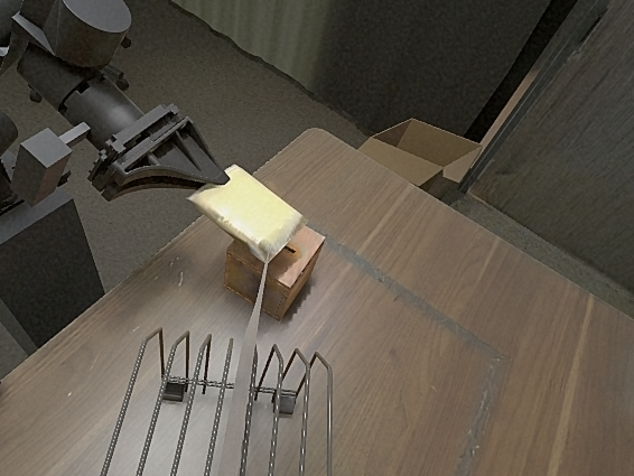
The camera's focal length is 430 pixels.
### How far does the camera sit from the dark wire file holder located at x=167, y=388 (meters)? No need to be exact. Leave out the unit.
0.5

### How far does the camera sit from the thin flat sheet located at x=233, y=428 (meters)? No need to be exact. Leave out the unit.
0.4

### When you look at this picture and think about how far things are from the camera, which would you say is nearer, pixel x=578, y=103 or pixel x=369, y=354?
pixel x=369, y=354

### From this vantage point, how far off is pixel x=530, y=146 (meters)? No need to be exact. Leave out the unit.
1.8

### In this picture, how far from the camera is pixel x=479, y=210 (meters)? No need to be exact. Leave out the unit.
2.1

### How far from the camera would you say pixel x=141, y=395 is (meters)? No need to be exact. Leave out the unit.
0.5

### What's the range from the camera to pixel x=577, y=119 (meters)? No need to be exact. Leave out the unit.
1.6

